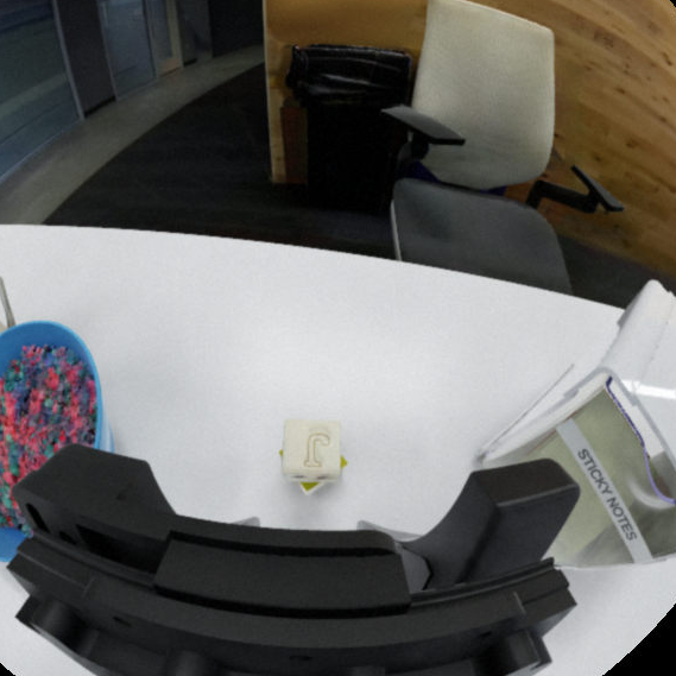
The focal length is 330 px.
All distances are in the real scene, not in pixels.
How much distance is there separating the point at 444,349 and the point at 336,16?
1.594 metres

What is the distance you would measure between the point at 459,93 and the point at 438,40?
0.526ft

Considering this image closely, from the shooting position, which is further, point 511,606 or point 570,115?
point 570,115

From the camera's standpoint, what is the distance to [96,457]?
4.3 cm

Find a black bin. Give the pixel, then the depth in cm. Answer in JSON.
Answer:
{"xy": [374, 81], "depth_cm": 103.2}

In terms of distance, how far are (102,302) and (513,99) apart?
1048mm

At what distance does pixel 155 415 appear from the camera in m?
0.214

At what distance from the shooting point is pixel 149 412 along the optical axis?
21.4 centimetres

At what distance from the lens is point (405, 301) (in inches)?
11.59

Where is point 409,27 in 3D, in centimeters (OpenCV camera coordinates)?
(36.7, -136.3, 95.9)

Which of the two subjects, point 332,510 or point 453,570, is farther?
point 332,510

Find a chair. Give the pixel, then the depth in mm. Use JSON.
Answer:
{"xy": [463, 86], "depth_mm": 655}

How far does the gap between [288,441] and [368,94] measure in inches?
55.84

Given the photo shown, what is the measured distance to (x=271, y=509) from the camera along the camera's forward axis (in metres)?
0.189

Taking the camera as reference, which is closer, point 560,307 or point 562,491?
point 562,491

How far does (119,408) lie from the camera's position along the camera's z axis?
0.694ft

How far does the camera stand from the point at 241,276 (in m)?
0.297

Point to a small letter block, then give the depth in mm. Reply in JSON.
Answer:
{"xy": [303, 442], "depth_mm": 159}

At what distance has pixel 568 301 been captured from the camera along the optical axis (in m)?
0.315

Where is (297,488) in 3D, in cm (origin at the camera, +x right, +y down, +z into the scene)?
(-2.5, 10.0, 19.8)
